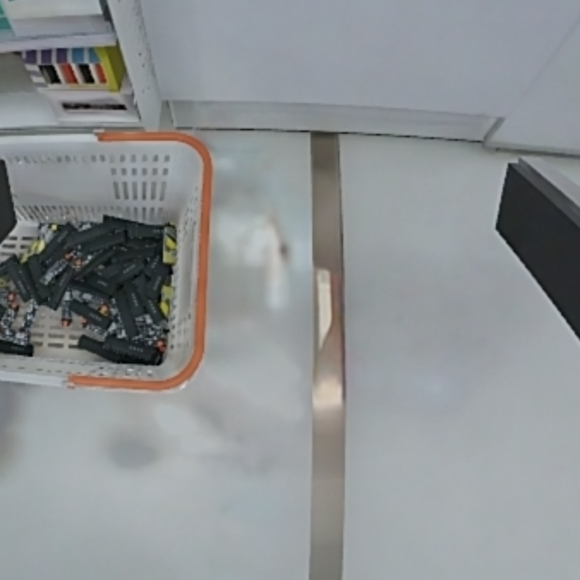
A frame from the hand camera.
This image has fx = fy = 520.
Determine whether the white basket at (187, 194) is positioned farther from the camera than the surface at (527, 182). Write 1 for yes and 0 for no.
1
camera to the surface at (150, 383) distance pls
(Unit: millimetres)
569 mm
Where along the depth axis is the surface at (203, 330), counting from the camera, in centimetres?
59.1 cm
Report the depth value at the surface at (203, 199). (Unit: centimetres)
63.0 cm
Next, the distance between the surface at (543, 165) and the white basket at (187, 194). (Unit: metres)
0.702 m
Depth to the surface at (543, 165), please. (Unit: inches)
3.0 in
